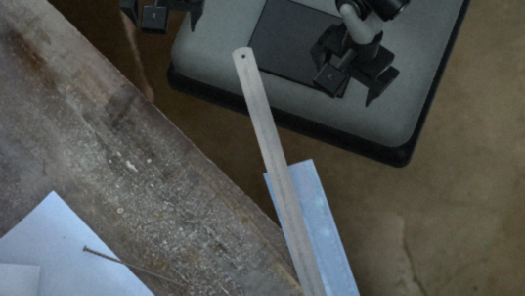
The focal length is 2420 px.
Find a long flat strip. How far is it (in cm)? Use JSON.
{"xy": [326, 244], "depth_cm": 349.4}
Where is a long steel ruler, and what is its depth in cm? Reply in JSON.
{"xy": [308, 258], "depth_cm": 348.5}
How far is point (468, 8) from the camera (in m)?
4.62
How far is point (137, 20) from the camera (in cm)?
395.7
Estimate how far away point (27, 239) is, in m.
3.50
